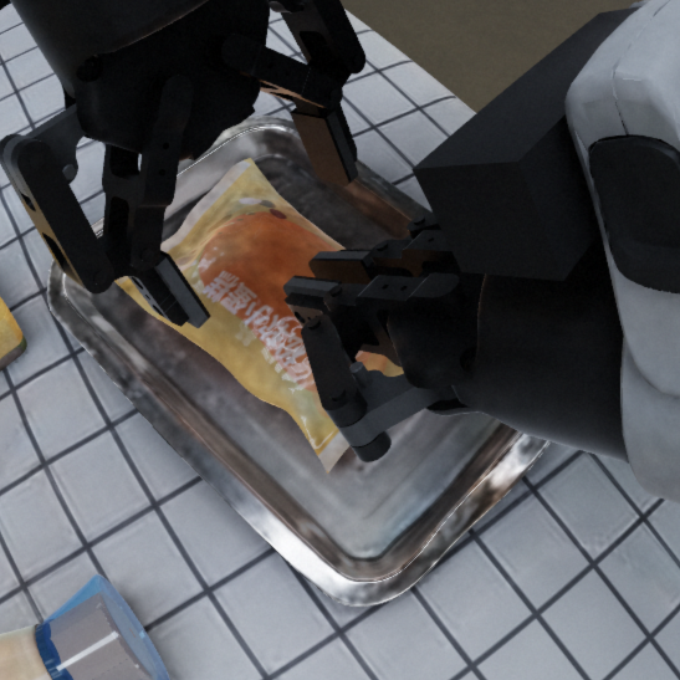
- point (192, 205) depth: 368 mm
- estimated 3D distance, point (44, 589) to point (134, 32): 238 mm
- deeper of point (134, 32) and point (451, 622): point (451, 622)
